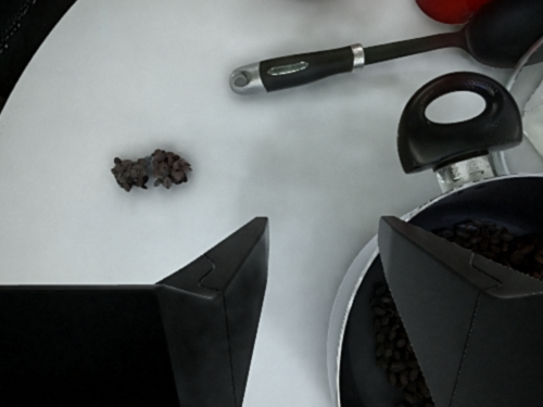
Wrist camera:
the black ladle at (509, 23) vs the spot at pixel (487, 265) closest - The spot at pixel (487, 265)
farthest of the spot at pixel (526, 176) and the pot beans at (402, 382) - The pot beans at (402, 382)
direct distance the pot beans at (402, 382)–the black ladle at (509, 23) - 0.351m
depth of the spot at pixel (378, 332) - 0.283m
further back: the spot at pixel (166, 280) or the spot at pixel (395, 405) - The spot at pixel (395, 405)
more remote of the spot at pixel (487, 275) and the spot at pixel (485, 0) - The spot at pixel (485, 0)
